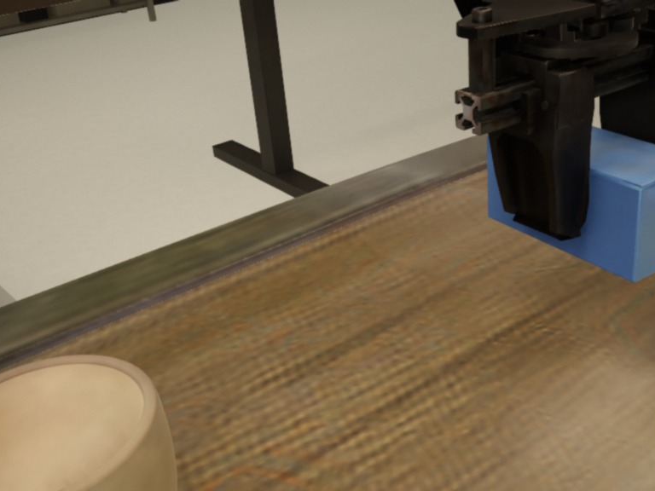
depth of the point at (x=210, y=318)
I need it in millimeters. It's 300mm away.
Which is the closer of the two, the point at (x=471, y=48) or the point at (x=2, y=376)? Closer: the point at (x=2, y=376)
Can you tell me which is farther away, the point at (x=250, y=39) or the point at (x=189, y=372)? The point at (x=250, y=39) is the farther one.
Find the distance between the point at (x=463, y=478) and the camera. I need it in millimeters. Its depth is about 216mm.
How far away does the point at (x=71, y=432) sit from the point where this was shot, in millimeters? It's roughly 184mm from the lens.
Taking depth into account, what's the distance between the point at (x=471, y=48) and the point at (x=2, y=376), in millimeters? My estimate is 134mm.
